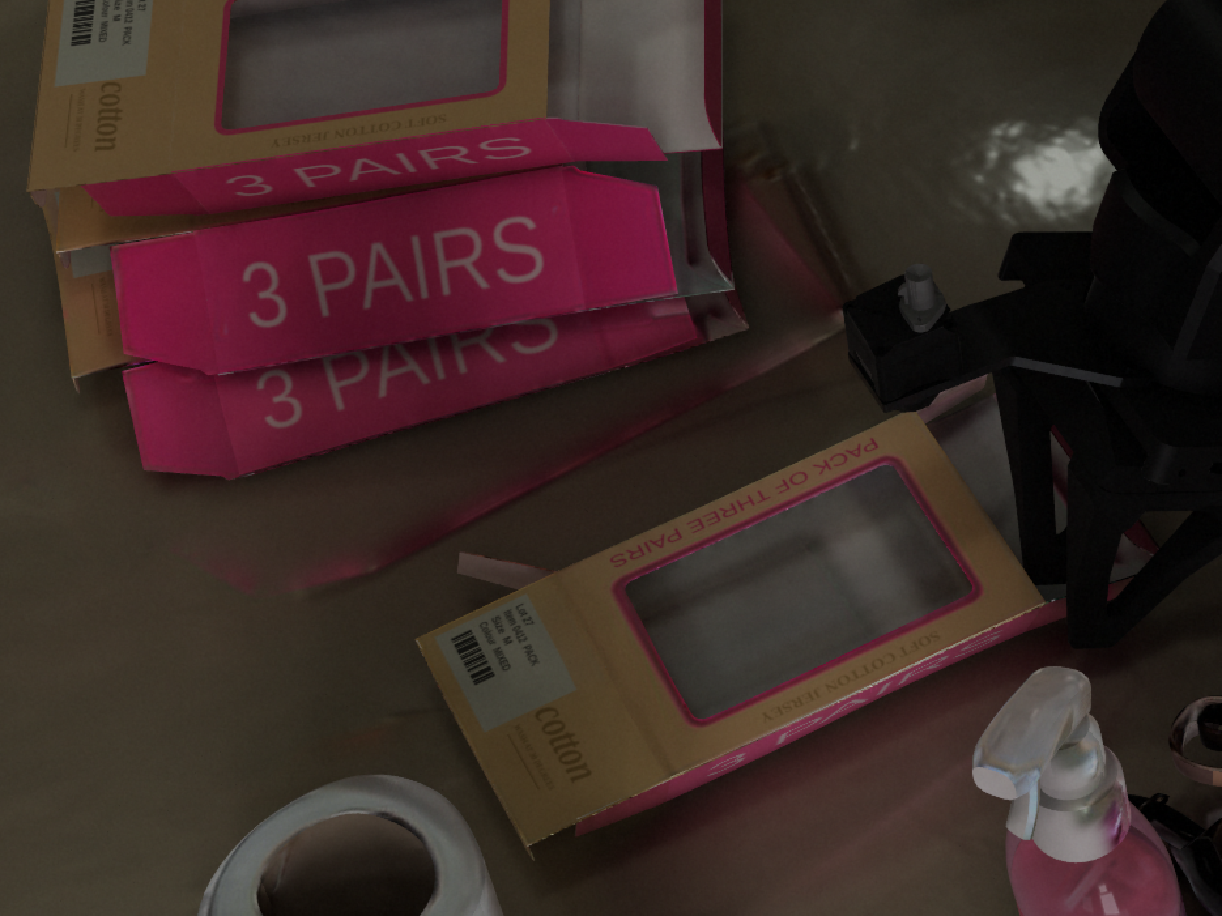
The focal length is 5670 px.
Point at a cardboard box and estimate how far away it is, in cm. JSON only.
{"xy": [464, 260], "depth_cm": 179.2}
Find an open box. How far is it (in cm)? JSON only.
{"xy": [929, 566], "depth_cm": 166.3}
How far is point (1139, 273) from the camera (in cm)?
156.7
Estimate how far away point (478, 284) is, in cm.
179.2
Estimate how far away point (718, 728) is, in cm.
164.1
